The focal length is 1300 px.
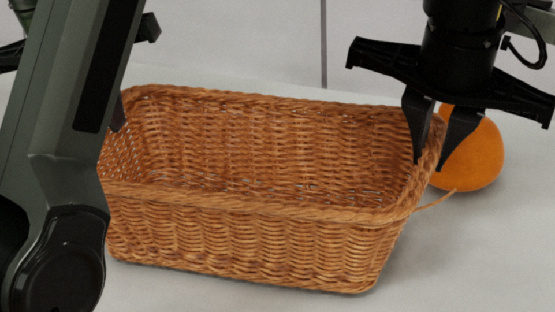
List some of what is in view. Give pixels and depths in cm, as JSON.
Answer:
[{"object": "brown wicker basket", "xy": [337, 159], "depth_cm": 112.0}]

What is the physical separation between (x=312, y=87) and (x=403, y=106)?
415 mm

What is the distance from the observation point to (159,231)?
1032mm

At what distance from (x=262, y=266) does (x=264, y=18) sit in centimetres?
45.8

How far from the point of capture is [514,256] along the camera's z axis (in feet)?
3.52

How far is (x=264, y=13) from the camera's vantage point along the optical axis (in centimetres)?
141.6

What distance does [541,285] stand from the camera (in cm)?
103.1

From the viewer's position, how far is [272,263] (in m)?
1.02

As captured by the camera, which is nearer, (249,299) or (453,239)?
(249,299)

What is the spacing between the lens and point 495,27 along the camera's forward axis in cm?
96.4

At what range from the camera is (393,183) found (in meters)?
1.11

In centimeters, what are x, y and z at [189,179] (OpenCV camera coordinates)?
(-7.9, 2.2, 116.4)

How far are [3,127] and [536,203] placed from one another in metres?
0.60

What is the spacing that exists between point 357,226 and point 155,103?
0.28 metres

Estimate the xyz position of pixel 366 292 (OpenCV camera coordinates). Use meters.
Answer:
(0.071, 0.108, 1.030)

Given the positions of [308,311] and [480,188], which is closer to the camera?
[308,311]

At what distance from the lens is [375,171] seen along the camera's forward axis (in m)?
1.11

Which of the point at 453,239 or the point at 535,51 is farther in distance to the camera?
the point at 535,51
